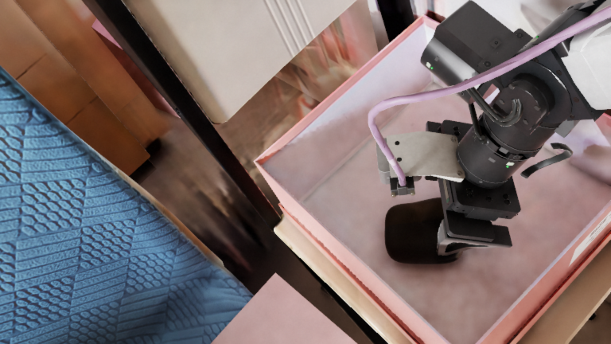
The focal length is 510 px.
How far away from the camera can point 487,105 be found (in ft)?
1.279

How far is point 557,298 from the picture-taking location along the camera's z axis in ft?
1.814

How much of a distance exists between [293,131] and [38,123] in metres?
0.288

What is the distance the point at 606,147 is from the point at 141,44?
1.630 feet

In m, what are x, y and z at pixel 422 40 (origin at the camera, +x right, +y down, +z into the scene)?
(0.162, -0.182, 0.703)

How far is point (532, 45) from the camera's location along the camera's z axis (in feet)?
1.146

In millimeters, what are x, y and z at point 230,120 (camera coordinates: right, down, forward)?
(-214, -146, 1449)

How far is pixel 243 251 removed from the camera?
1202 mm

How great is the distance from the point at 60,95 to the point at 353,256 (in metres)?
0.858

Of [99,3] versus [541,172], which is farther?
[541,172]

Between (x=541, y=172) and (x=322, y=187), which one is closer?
(x=541, y=172)

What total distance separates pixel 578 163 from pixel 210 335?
1.644ft

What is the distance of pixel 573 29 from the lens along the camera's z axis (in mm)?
308

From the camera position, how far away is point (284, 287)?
64.9 centimetres

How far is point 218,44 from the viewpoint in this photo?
538mm

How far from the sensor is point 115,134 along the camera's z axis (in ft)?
4.089

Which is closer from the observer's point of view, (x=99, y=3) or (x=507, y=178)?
(x=99, y=3)
